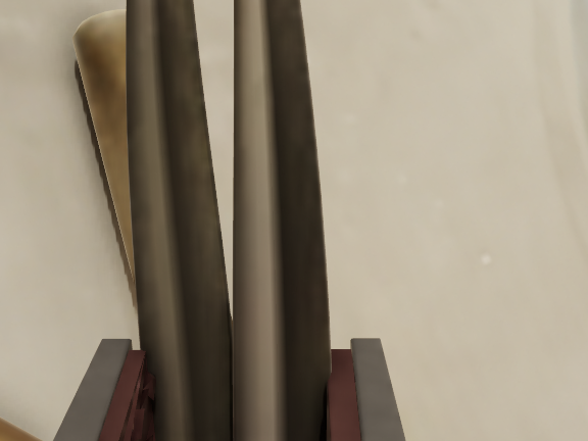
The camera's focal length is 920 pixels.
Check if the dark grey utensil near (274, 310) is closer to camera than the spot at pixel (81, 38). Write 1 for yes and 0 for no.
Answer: 1
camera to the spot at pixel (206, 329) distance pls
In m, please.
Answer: Maybe 0.10 m.
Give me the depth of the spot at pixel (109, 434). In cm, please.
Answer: Its depth is about 9 cm.
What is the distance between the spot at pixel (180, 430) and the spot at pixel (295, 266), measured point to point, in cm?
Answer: approx 3 cm
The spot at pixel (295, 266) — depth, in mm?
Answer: Maybe 96 mm.
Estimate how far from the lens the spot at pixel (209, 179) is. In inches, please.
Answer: It's 4 in away.
